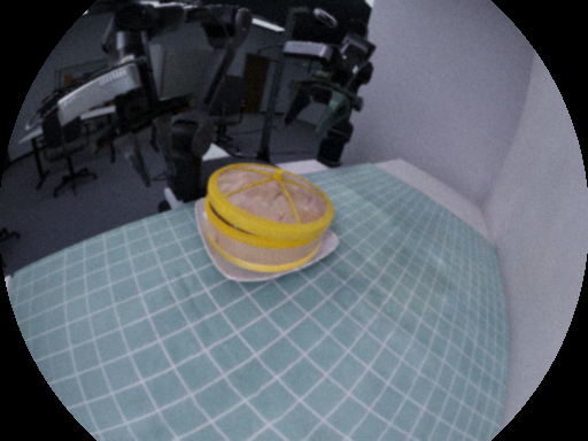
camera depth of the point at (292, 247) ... 28.0 cm
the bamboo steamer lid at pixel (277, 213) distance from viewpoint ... 27.3 cm
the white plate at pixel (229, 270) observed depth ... 28.4 cm
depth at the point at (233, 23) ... 25.6 cm
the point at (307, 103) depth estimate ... 33.7 cm
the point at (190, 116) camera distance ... 33.6 cm
